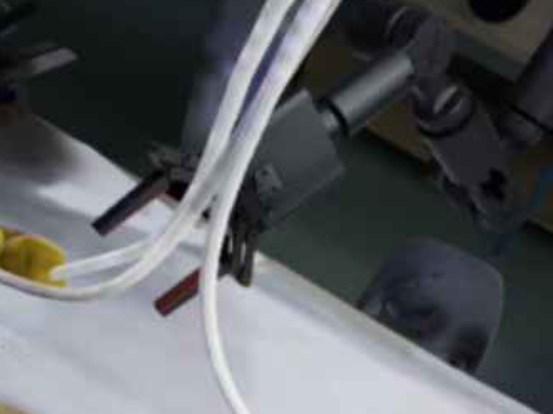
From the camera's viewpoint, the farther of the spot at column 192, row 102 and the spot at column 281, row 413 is the spot at column 192, row 102.
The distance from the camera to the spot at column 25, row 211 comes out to 109.5 cm.
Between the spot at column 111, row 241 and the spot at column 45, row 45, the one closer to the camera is the spot at column 111, row 241.
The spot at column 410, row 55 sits 66.9 cm from the camera.
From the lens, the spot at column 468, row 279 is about 156.1 cm away.
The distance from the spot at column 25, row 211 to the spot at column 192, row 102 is 33.6 cm.
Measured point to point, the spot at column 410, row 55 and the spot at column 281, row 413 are 50.9 cm apart.
